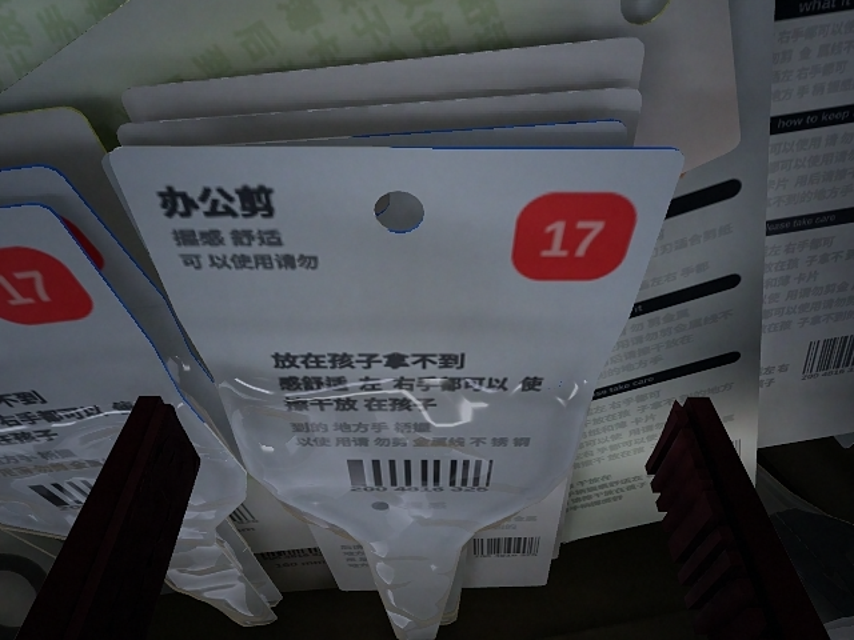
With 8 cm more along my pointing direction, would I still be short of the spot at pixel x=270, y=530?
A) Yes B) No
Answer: B)
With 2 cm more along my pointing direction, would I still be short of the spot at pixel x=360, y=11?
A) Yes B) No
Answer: A)
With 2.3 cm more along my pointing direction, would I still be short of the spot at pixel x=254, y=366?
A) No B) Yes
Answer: A)
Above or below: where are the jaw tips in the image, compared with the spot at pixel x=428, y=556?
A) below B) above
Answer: B)
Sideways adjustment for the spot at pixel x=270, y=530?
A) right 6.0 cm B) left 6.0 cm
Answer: B)
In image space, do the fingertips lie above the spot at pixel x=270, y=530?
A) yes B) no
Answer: A)
